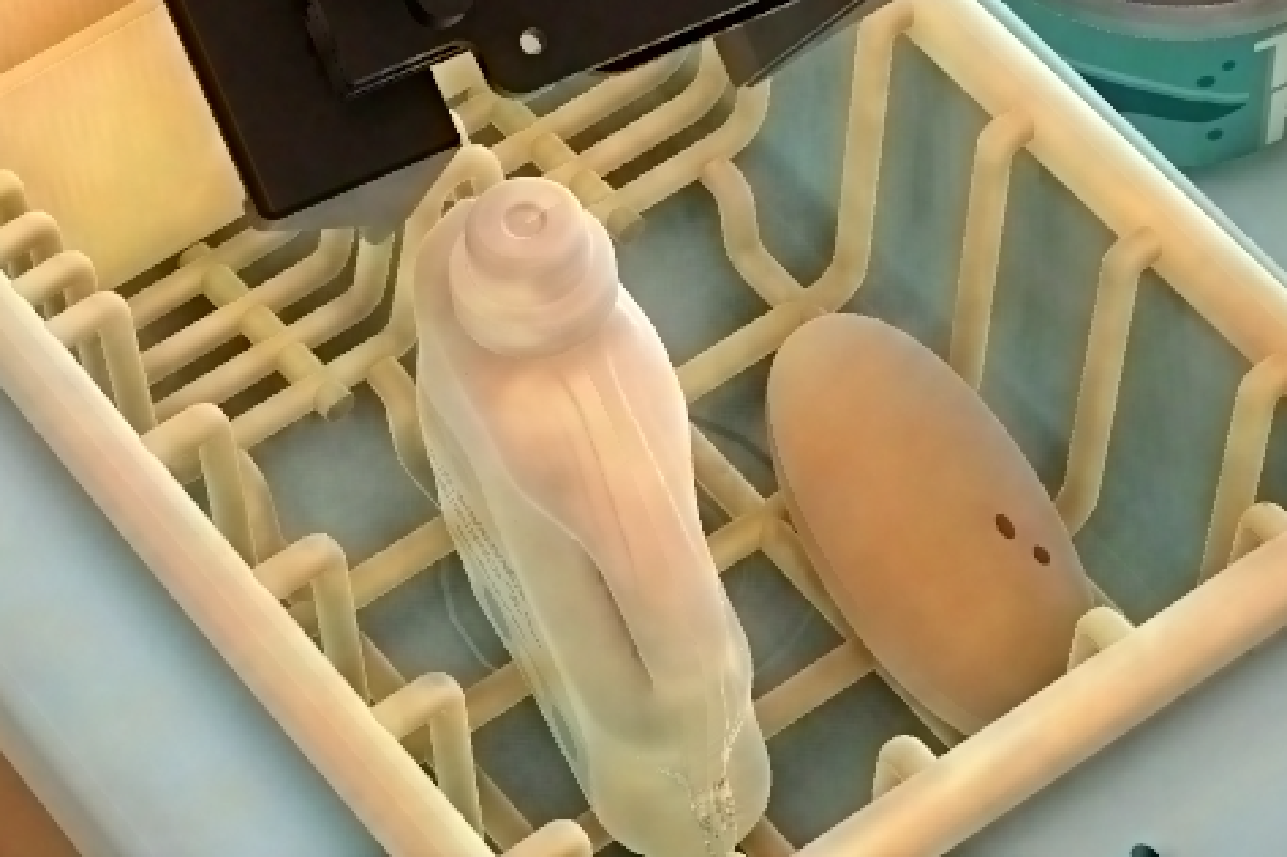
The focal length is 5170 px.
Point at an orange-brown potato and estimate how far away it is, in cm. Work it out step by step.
Location: (956, 594)
Opposite edges: (819, 576), (1017, 444)
Size in pixels = sqrt((1017 - 819)^2 + (576 - 444)^2) = 238 px
True size: about 3.0 cm
Distance = focal length * true size / size in pixels = 5170 * 3.0 / 238 = 65.2 cm
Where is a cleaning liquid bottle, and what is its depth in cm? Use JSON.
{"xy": [594, 521], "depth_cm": 59.6}
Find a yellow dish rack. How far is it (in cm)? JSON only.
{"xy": [9, 213], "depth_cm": 65.5}
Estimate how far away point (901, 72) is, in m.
0.69
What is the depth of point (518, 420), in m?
0.59
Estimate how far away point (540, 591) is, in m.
0.62
